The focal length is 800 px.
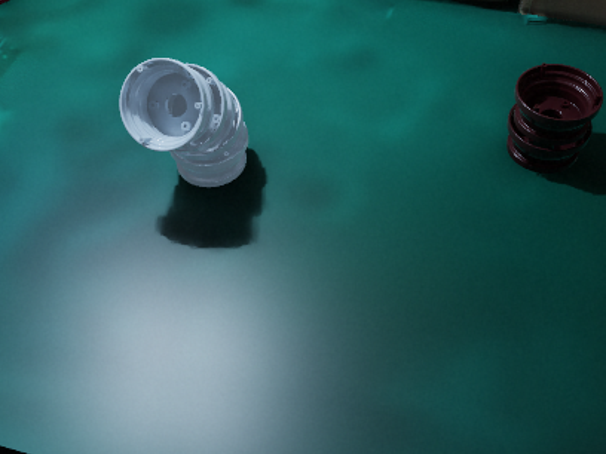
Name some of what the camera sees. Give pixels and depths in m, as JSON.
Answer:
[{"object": "dark cup", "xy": [569, 100], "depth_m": 0.589}]

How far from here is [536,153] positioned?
1.881 feet

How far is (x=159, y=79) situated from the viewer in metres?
0.537

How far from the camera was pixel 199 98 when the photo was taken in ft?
1.743

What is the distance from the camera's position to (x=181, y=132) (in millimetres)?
538

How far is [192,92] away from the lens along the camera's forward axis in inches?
20.94

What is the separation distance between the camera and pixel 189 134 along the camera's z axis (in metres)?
0.523

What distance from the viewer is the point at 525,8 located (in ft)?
2.261

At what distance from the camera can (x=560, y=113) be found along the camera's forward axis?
583mm
